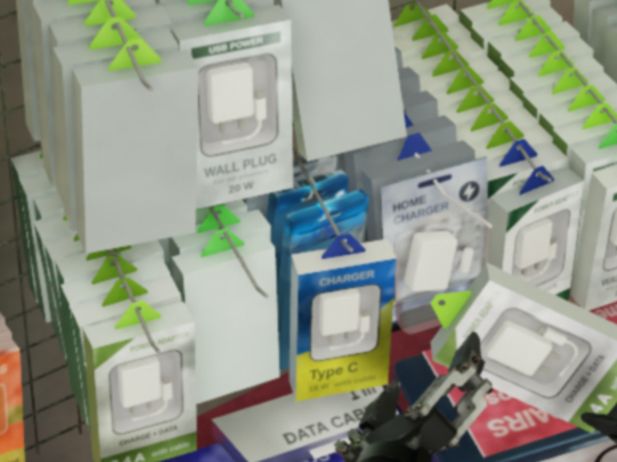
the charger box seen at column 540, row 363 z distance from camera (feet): 4.7
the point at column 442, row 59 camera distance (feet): 5.7
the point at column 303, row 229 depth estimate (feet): 5.1
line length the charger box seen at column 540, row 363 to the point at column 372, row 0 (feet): 1.1
